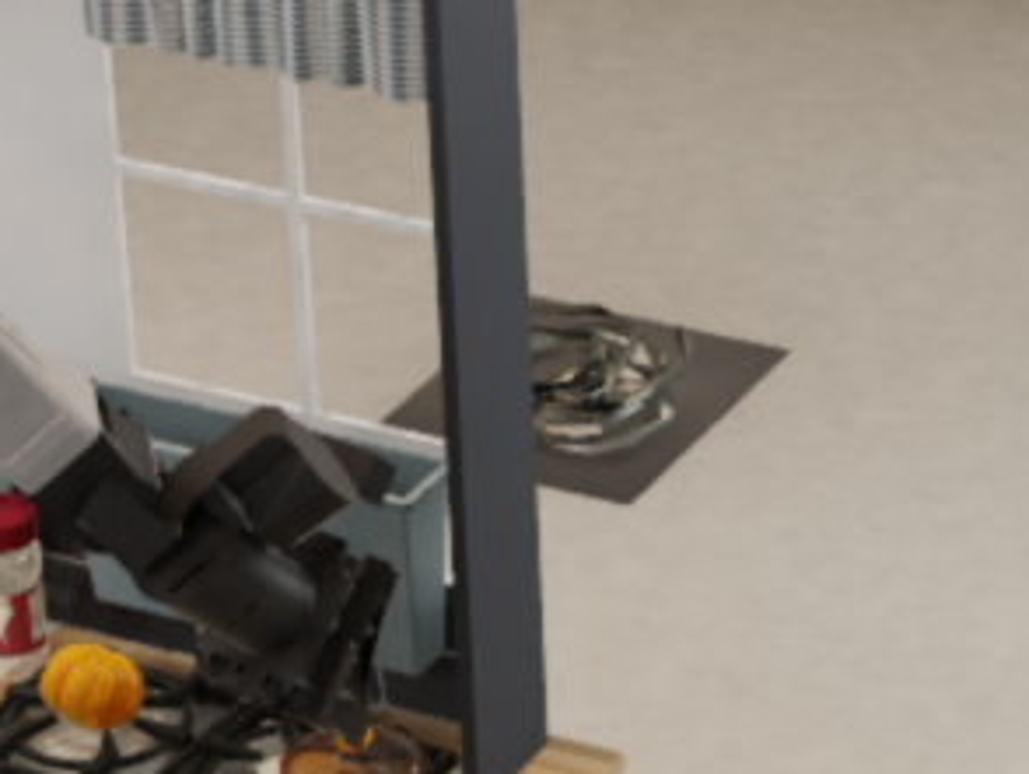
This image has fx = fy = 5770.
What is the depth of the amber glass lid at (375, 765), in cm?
336.9
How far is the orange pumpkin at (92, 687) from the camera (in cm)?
337.1
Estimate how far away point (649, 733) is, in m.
4.440
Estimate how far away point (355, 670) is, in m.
3.255
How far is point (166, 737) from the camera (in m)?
3.392
